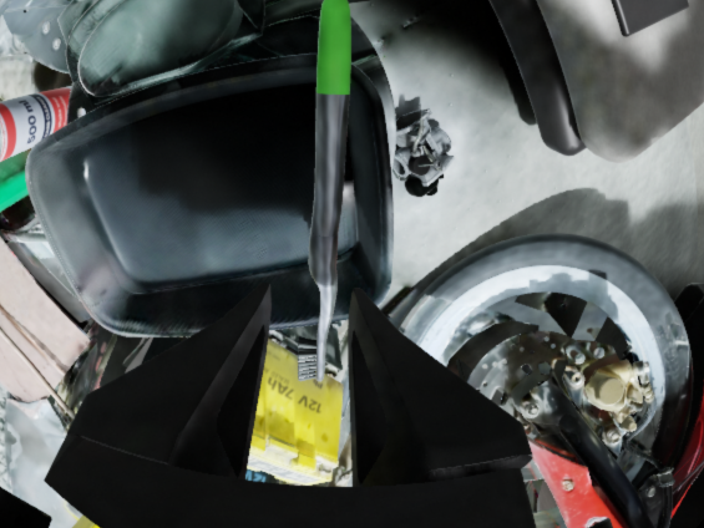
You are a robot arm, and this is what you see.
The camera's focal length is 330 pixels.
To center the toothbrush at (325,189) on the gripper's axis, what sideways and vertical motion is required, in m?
Right: 0.005 m; up: 0.032 m
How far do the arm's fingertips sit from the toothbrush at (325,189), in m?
0.039 m
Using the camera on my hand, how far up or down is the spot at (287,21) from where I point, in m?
Up: 0.095 m
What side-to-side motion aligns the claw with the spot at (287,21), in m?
Left: 0.014 m
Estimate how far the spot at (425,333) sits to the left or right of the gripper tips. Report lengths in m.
Right: 0.161 m
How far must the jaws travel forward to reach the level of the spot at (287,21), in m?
0.077 m
